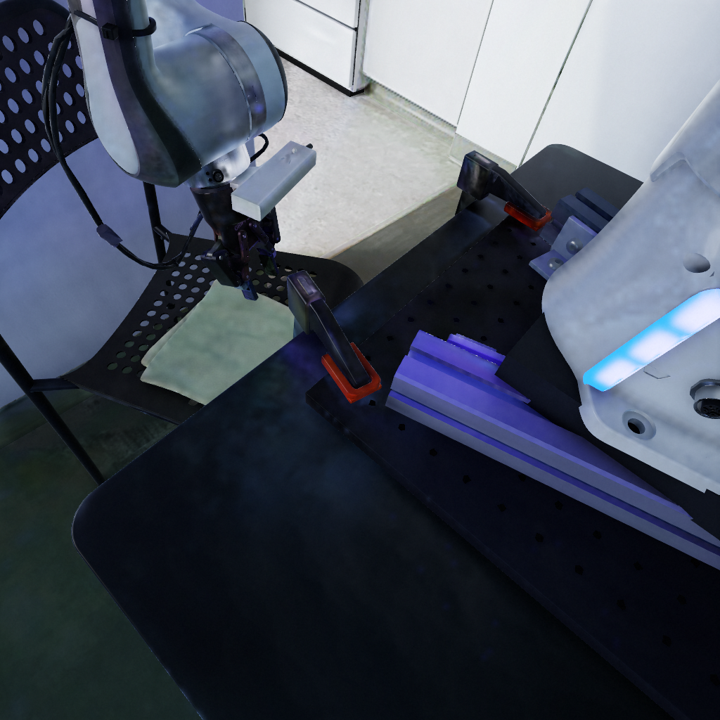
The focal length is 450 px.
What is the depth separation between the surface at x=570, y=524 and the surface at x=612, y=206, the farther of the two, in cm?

11.4 cm

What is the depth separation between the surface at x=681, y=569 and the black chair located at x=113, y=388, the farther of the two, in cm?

36.5 cm

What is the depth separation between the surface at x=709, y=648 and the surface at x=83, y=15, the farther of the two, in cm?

7.8 cm

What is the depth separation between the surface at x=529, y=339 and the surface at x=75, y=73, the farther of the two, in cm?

31.2 cm

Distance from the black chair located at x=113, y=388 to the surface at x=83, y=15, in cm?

44.0 cm

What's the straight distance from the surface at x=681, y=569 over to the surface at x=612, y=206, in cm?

27.7 cm

